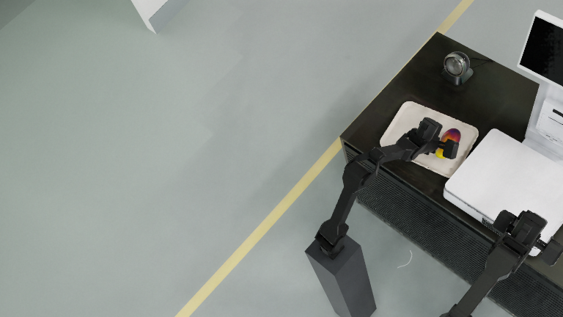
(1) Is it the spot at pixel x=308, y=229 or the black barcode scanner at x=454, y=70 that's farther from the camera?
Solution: the spot at pixel x=308, y=229
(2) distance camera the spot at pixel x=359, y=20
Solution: 362 cm
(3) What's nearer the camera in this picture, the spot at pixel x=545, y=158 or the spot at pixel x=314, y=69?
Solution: the spot at pixel x=545, y=158
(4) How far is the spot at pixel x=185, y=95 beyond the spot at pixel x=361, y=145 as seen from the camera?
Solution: 134 cm
